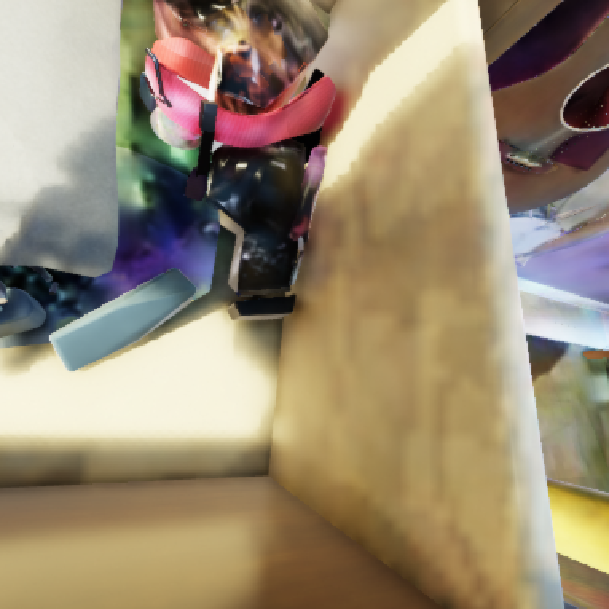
**So which is further, the coiled red collar at 171,58 or point 357,603?**
The coiled red collar at 171,58.

**Point 412,471 and point 125,45: how much farther off is the second one? Say it as you would aloud.**
Sixty-three millimetres.

**If you measured straight from the coiled red collar at 171,58 to point 510,75 with a ruler, what would you get? Say it as you would aloud.**
Four hundred fifty-nine millimetres.

**Point 289,467 is how far from the camera? Say it as you would aloud.**
One hundred eighty-six millimetres.

**What depth would a depth sensor at the camera report for point 510,75? Say it as you would aloud.**
Four hundred four millimetres.

